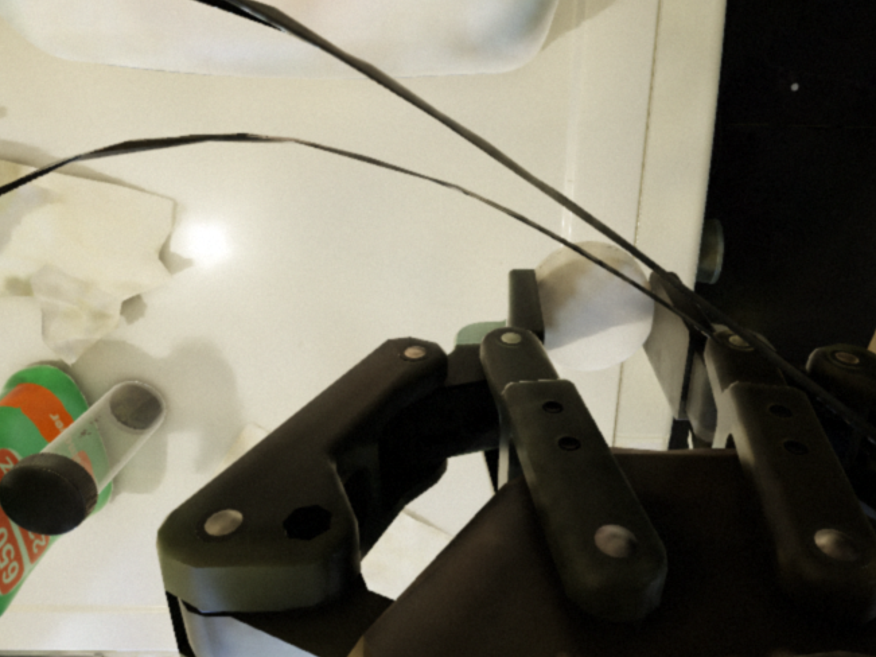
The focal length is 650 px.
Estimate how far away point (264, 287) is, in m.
0.437
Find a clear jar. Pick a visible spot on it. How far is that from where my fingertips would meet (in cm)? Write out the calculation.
Where the fingertips would meet: at (587, 302), depth ≈ 17.2 cm
Clear jar: at (96, 440), depth ≈ 39.4 cm
Ahead = object depth - fingertip depth = 39.4 - 17.2 = 22.2 cm
Right of the fingertips ≈ -26.9 cm
Down from the fingertips ≈ 8.9 cm
Distance = √(ahead² + right² + down²) = √(22.2² + (-26.9)² + 8.9²) = 36.0 cm
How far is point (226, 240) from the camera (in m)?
0.426
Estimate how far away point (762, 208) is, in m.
1.462
